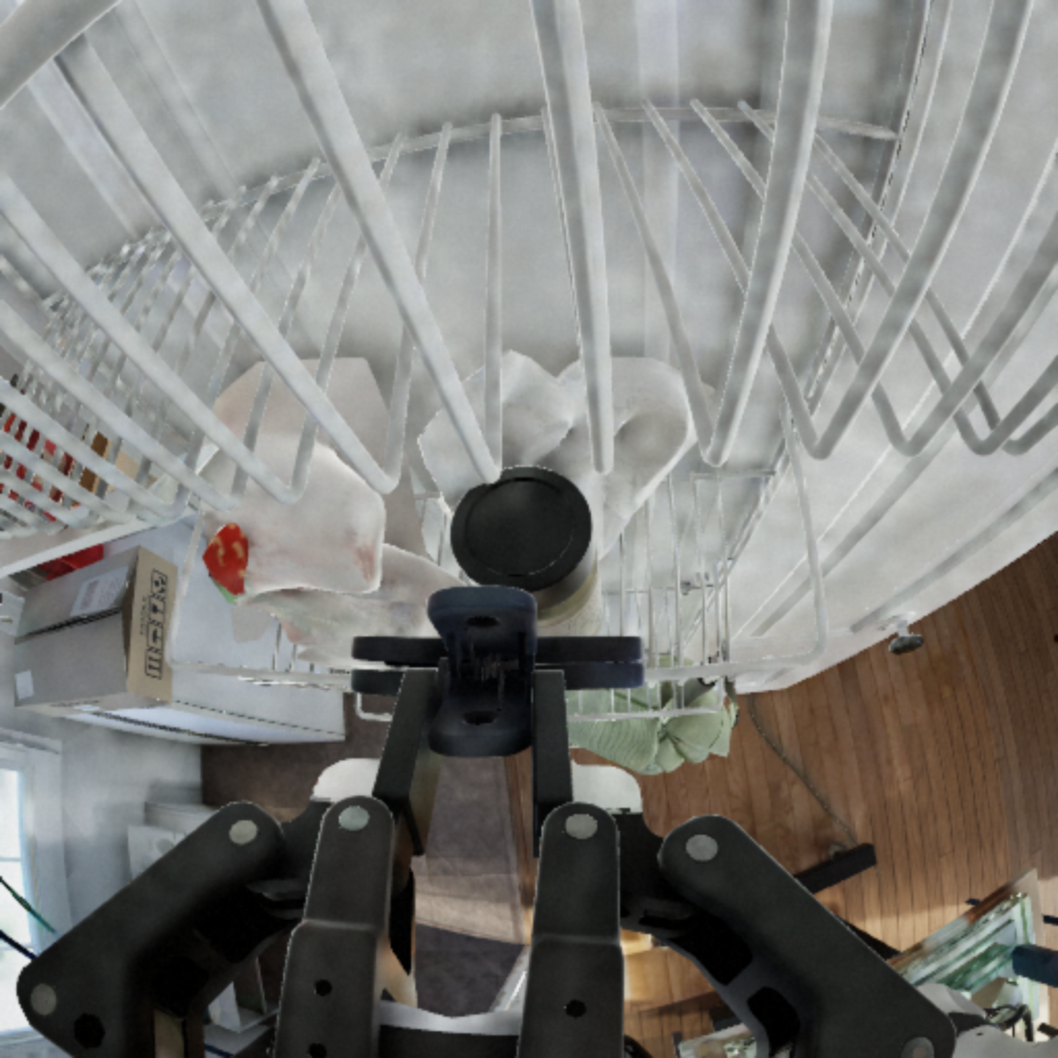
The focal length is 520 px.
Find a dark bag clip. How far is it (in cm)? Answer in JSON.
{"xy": [482, 697], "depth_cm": 12.0}
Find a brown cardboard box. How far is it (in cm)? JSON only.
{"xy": [89, 668], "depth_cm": 69.4}
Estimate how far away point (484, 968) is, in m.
1.12
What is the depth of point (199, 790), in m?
1.42
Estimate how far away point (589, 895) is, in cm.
6.0
